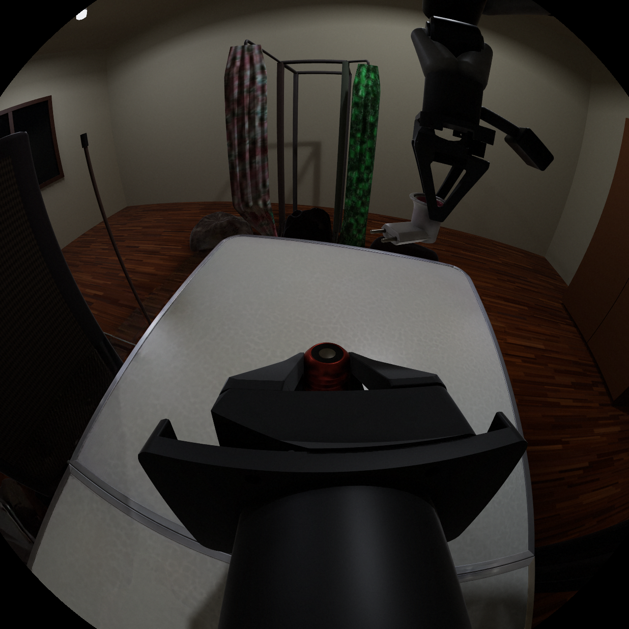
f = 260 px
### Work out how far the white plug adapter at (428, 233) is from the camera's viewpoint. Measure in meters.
0.250 metres.

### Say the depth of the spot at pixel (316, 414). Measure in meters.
0.066 metres.

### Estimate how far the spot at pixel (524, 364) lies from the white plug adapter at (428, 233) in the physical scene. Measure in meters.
1.513 metres.

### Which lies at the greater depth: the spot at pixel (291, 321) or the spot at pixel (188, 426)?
The spot at pixel (291, 321).

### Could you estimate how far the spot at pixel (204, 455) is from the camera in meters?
0.049 metres.

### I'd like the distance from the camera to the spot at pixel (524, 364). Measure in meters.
1.193 metres.

